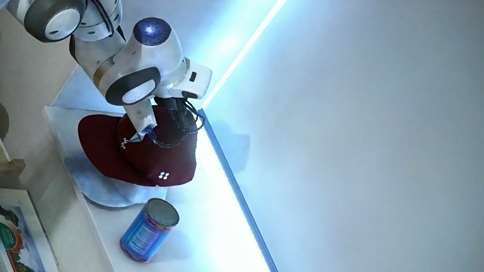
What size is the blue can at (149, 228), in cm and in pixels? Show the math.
Actual size ≈ 13.4 cm
Edge pixels: (128, 257), (169, 203)
Size in pixels = √((169 − 128)² + (257 − 203)²) = 68 px
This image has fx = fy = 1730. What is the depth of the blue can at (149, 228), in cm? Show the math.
Distance = focal length × actual size ÷ size in pixels = 1730 × 13.4 ÷ 68 = 340.9 cm
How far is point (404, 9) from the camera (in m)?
3.340
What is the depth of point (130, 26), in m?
3.539
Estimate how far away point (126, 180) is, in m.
3.455
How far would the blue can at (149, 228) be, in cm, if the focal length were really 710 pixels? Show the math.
Distance = focal length × actual size ÷ size in pixels = 710 × 13.4 ÷ 68 = 139.9 cm
